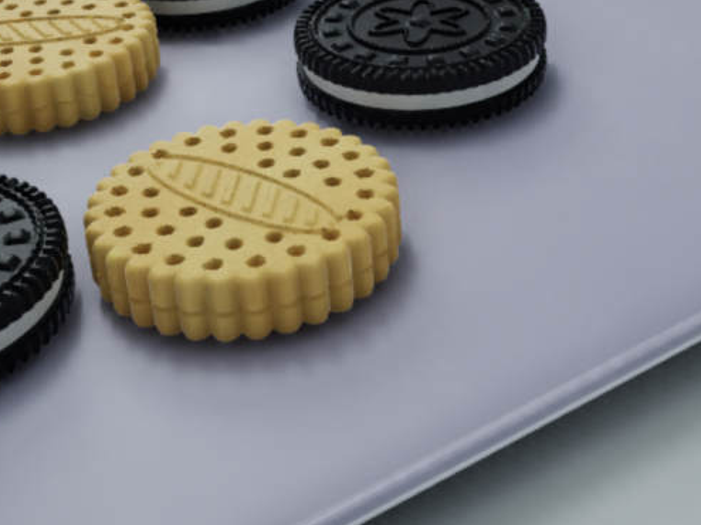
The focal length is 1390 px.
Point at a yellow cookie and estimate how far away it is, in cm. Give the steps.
Pixel: (321, 224)
Edge pixels: (86, 243), (400, 216)
Size in the image = √((400 - 86)² + (243 - 216)²) = 315 px
Physical size ≈ 4.7 cm
Distance from the camera = focal length × physical size / size in the image = 1390 × 4.7 / 315 = 20.7 cm
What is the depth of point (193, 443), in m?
0.184
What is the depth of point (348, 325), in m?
0.205
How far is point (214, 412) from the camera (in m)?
0.189
